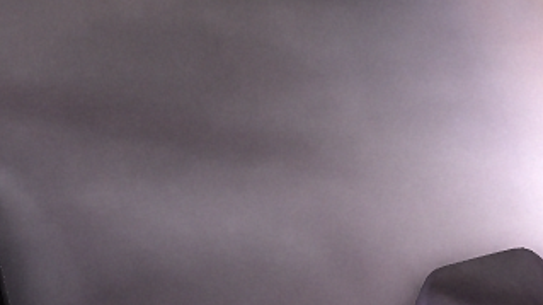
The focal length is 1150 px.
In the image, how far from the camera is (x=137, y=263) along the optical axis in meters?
0.365

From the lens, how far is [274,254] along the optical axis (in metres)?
0.369

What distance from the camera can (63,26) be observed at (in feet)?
1.295

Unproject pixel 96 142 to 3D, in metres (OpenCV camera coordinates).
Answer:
(-0.058, -0.003, 0.379)

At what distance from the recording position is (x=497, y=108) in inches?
15.58

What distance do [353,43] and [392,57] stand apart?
1.4 centimetres

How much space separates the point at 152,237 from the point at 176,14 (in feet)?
0.267

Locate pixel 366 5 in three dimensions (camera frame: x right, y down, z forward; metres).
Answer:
(0.034, -0.051, 0.407)

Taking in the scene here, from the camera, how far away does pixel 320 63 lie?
39.7 cm

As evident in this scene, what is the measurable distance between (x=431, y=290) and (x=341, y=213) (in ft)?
0.128

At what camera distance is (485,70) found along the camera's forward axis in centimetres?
40.1

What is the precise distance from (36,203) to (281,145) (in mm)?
82

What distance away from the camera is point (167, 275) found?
1.194 ft

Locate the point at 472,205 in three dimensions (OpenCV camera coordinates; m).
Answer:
(0.067, 0.018, 0.381)

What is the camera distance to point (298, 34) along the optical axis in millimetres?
401

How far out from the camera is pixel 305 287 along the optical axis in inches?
14.40
